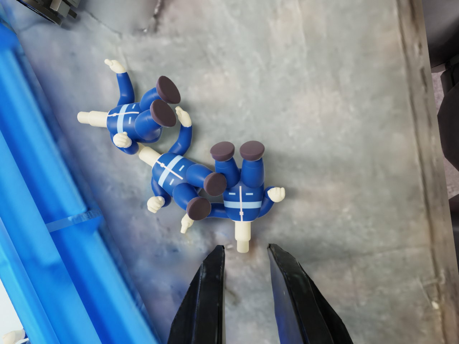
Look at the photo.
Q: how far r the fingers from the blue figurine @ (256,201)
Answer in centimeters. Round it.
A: 2 centimeters
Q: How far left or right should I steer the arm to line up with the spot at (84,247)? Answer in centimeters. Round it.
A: 9 centimeters to the left
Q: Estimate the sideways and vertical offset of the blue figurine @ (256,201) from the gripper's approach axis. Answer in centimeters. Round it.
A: 1 centimeter to the right, 2 centimeters up
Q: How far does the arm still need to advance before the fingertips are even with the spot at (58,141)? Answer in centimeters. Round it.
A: 5 centimeters
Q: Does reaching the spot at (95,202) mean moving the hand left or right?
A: left
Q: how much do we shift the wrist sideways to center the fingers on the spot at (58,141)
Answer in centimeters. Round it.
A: 11 centimeters to the left
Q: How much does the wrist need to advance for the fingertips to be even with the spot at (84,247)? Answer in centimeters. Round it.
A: 1 centimeter
